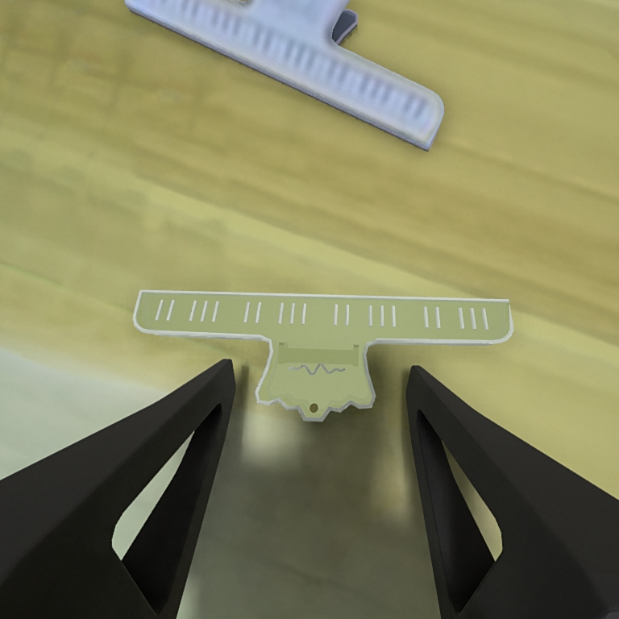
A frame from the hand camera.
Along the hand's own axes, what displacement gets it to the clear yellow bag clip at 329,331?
0.2 cm right, 0.9 cm up and 1.4 cm forward to get there.

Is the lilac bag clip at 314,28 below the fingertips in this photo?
No.

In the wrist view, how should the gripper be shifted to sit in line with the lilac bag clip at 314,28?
0.3 cm left and 10.8 cm up should do it.

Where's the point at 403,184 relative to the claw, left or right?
Looks like right.

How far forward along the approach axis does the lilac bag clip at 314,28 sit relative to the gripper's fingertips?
The lilac bag clip at 314,28: 8.3 cm.

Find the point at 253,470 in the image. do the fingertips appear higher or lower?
In the image, the fingertips appear higher than the point at 253,470.

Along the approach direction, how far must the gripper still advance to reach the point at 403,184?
Still 5.6 cm.

